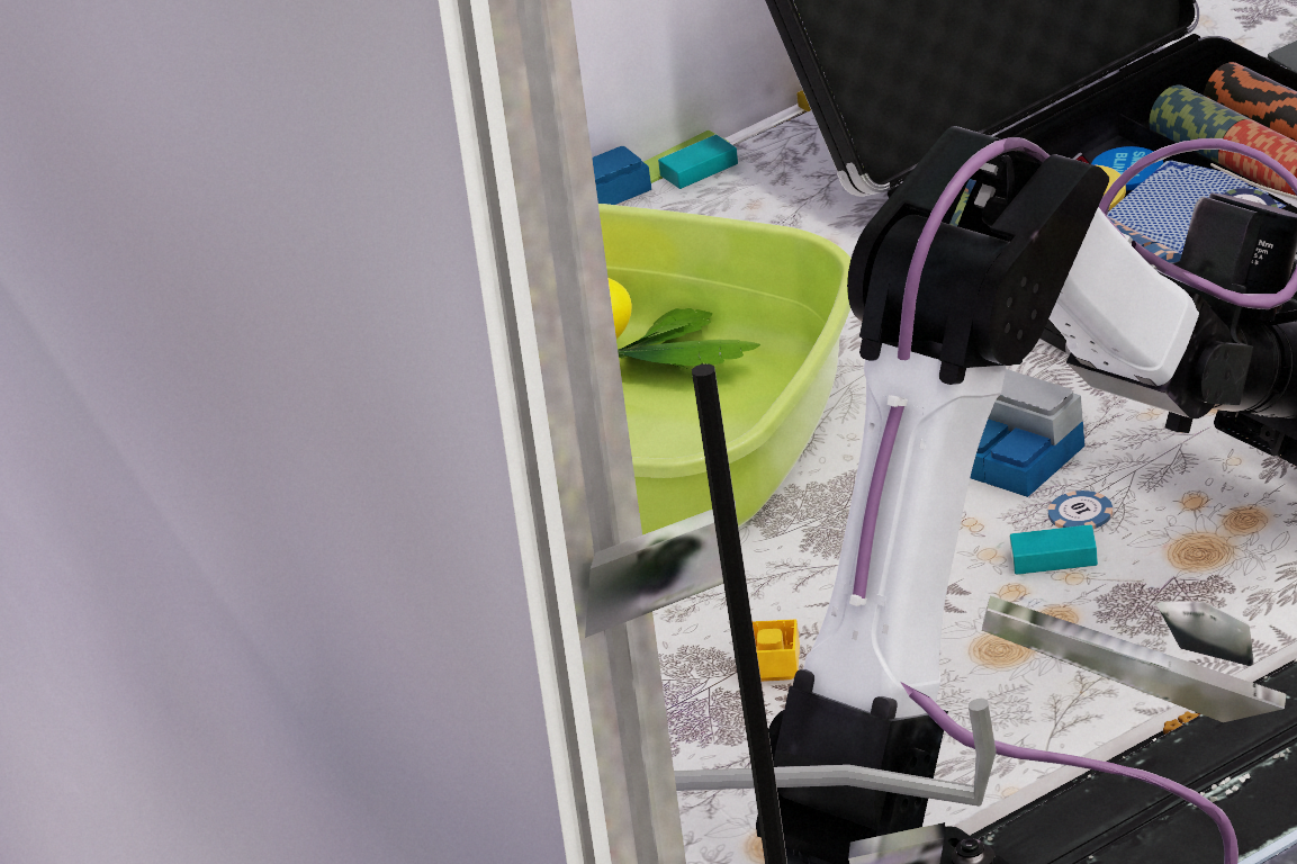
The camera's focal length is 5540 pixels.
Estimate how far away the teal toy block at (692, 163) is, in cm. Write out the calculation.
True size ≈ 5.3 cm
Edges: (662, 176), (734, 146)
Size in the image = √((734 − 662)² + (176 − 146)²) = 78 px
Depth = focal length × true size ÷ size in the image = 5540 × 5.3 ÷ 78 = 376.4 cm
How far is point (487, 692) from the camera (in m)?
2.514
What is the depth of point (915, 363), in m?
2.922
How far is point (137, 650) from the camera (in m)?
2.852
